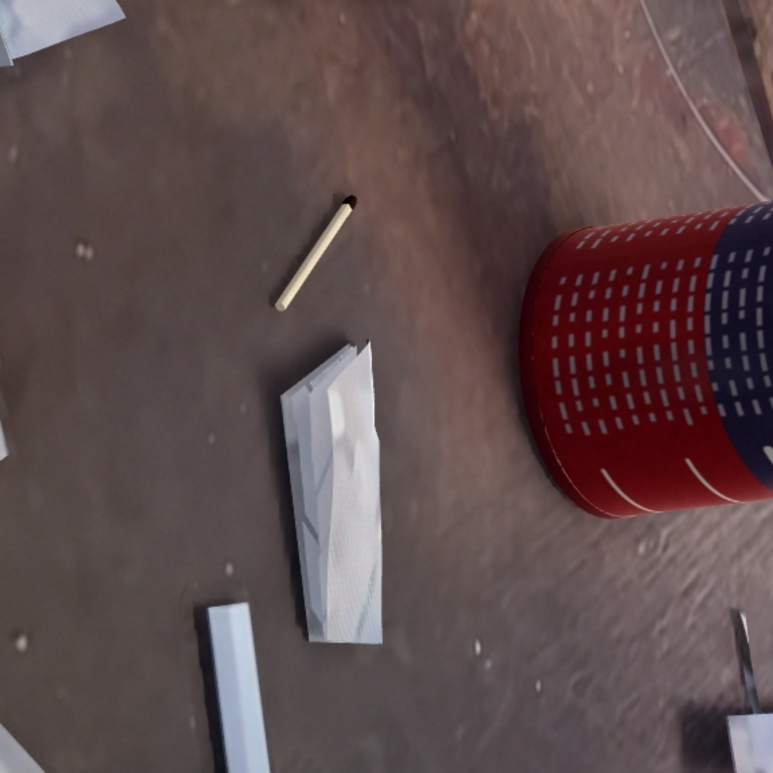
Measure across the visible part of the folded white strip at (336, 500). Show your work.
Physical size: about 5.8 cm
Endpoints: (324, 362), (350, 642)
Size in pixels = sqrt((350 - 324)^2 + (642 - 362)^2) = 281 px
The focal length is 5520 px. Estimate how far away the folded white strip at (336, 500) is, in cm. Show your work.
Distance from the camera = focal length * physical size / size in pixels = 5520 * 5.8 / 281 = 113.9 cm
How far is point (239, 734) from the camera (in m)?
1.09
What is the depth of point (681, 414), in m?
1.18
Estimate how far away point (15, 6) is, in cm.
103.7
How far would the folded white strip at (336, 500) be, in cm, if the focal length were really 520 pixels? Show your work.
Distance from the camera = focal length * physical size / size in pixels = 520 * 5.8 / 281 = 10.7 cm
